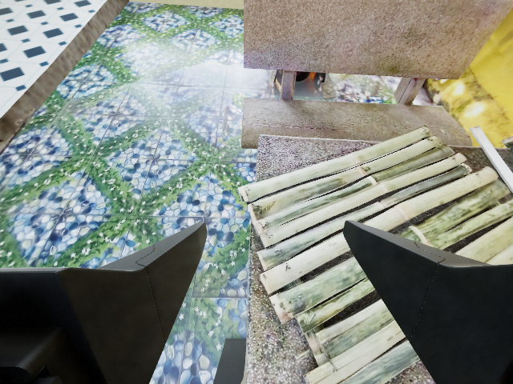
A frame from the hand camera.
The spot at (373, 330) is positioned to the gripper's right.
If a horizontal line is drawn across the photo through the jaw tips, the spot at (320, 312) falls below it.
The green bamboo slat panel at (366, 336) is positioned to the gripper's right.
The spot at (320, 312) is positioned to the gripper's right.
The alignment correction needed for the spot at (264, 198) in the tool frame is 4 millimetres to the right and 69 millimetres down.
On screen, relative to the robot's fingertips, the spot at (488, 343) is lower.
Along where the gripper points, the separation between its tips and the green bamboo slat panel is 94 millimetres.
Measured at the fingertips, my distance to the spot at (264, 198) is 257 millimetres.
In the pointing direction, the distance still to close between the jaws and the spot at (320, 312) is 113 millimetres.
